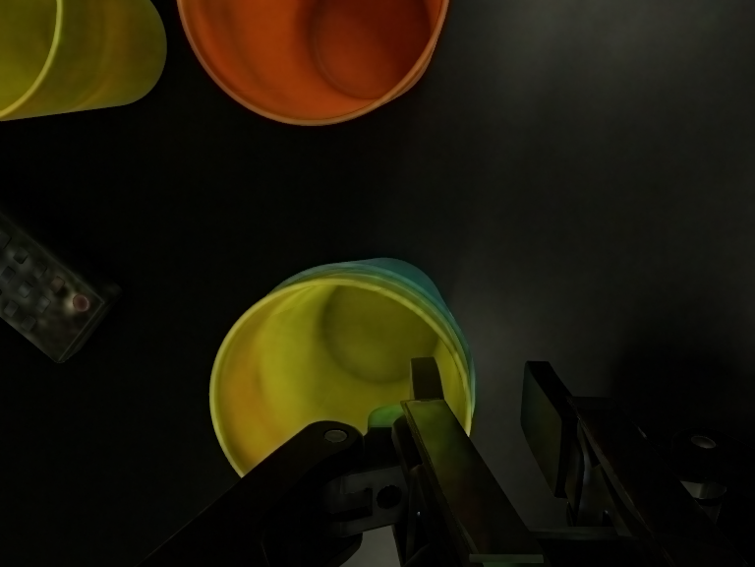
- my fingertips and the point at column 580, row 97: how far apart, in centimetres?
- 13.6 centimetres, roughly.
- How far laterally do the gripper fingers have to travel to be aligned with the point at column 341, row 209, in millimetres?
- 48 millimetres left.
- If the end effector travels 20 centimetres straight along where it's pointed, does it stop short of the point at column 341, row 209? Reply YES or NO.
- NO
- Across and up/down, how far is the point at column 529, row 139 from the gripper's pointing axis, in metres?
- It's 0.033 metres right and 0.074 metres up.
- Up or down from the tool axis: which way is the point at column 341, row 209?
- You'd move up.
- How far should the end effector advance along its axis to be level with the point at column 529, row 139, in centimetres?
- Looks like 9.0 centimetres.
